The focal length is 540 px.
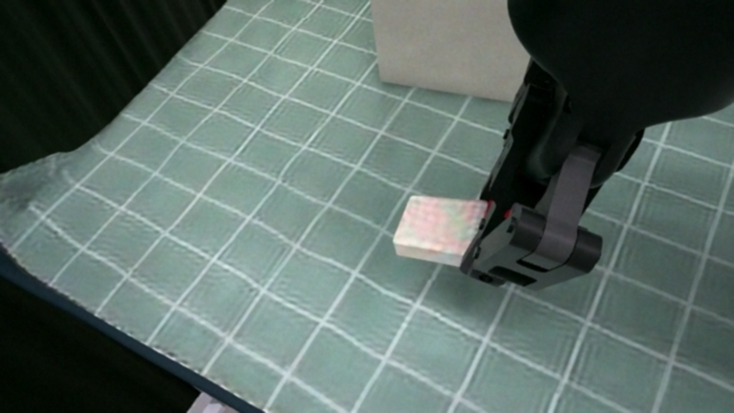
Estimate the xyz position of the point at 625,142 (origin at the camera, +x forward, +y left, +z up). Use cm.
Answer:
(15.1, -7.3, 1.8)

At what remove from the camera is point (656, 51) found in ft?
0.415

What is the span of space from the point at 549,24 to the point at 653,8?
0.087 ft

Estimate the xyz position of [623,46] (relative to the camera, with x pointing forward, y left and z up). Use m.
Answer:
(0.129, -0.062, 0.038)

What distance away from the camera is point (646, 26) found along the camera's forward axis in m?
0.123

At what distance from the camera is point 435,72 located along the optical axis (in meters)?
0.430

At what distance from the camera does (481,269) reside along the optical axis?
0.654ft

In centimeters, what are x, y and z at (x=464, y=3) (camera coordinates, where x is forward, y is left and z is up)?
(37.0, -6.7, 14.0)

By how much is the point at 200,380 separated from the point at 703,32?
1.030ft

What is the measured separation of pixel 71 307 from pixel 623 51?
37.7cm

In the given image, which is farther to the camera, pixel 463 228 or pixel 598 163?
pixel 463 228

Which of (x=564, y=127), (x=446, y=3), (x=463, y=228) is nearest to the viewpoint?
(x=564, y=127)

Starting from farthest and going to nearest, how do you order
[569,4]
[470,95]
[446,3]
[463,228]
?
[470,95] > [446,3] > [463,228] > [569,4]

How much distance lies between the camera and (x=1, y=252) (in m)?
0.406

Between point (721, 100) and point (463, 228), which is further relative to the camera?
point (463, 228)

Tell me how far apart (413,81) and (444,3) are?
3.25 inches

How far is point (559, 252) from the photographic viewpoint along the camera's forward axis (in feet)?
0.498

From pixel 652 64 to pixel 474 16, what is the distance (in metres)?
0.265

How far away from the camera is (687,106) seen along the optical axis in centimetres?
13.9

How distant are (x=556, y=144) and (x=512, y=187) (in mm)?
42

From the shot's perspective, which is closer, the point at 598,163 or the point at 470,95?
the point at 598,163

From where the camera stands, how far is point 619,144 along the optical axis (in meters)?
0.151

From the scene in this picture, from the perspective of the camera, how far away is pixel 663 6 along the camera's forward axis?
11.8 cm
